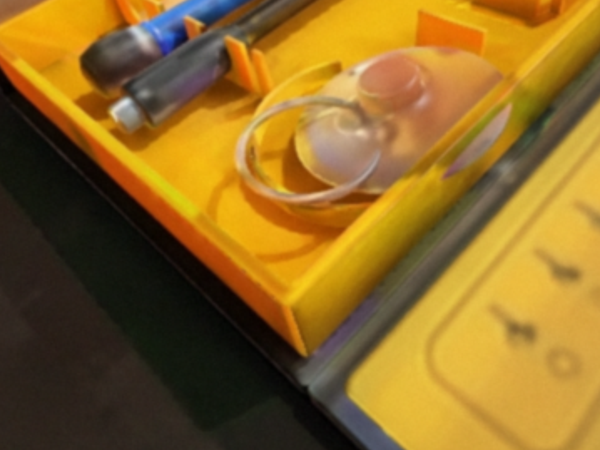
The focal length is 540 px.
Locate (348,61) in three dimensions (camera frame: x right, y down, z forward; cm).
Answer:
(1.0, -3.4, 10.7)

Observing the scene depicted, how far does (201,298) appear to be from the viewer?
3.42 inches

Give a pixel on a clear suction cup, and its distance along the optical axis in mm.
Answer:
(365, 107), 82 mm

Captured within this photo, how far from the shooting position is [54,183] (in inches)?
4.29

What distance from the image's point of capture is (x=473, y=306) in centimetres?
7.4

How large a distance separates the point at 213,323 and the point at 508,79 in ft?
0.188

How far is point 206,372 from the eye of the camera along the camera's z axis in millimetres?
80

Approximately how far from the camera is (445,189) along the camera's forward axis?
77 mm

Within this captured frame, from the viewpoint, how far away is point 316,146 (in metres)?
0.085

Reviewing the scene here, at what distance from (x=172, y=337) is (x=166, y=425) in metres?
0.013

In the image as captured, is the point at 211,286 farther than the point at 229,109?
No

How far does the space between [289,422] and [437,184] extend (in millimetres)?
37

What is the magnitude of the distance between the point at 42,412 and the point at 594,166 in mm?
90

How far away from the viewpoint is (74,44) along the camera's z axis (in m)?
0.127

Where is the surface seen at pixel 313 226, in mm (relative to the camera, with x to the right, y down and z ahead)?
(2, 0, 84)

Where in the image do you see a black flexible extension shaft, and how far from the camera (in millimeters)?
[198, 69], 100 millimeters

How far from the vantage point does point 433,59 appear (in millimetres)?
88
